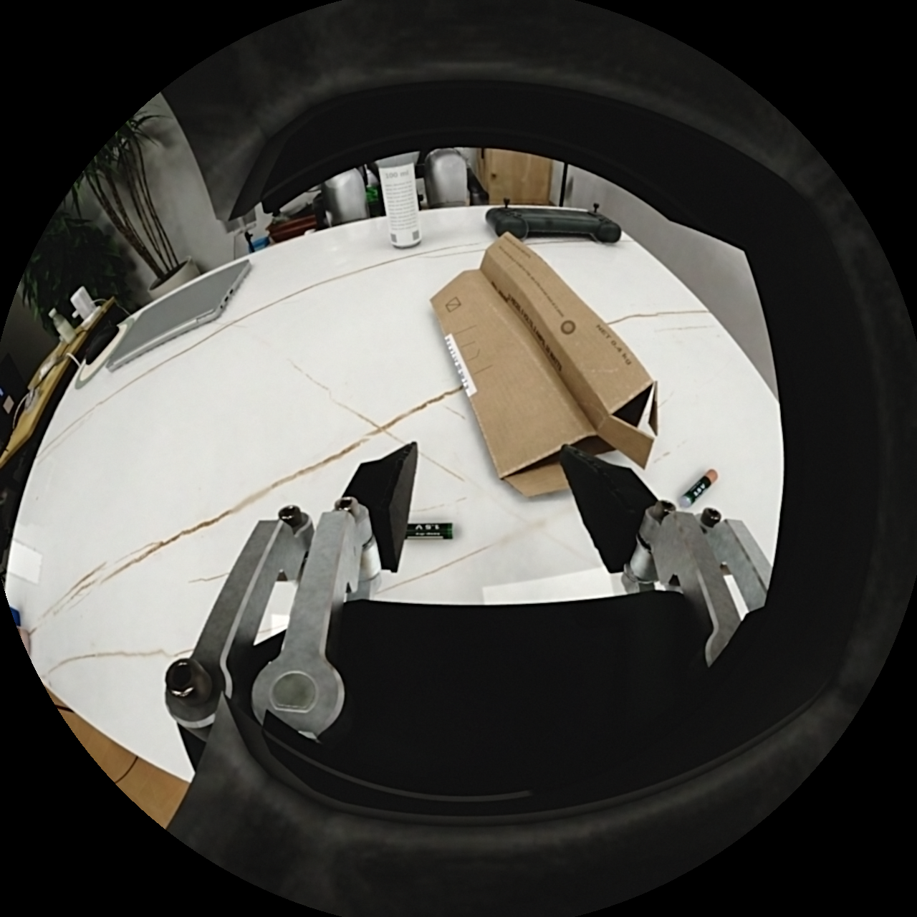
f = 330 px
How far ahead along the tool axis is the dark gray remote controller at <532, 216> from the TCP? roughly 35.8 cm
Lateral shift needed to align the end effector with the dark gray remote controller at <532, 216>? right by 8.7 cm
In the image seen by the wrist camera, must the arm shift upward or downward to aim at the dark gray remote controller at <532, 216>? up
